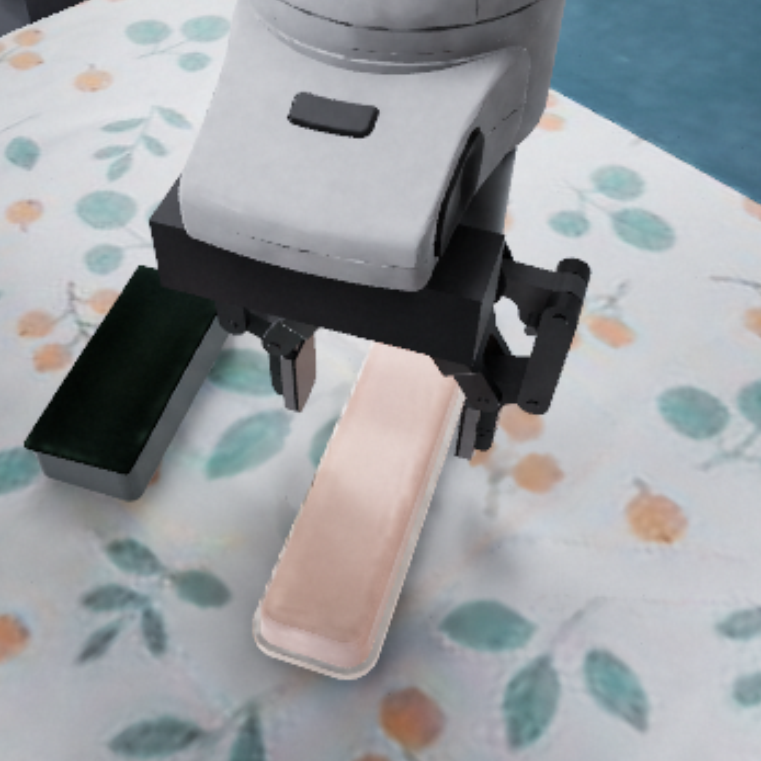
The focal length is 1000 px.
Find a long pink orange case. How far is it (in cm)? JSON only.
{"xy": [343, 516], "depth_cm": 40.1}
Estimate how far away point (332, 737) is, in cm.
36.5
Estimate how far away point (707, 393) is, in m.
0.466
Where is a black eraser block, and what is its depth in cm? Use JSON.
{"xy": [112, 435], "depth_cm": 42.2}
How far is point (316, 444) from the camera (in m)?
0.451
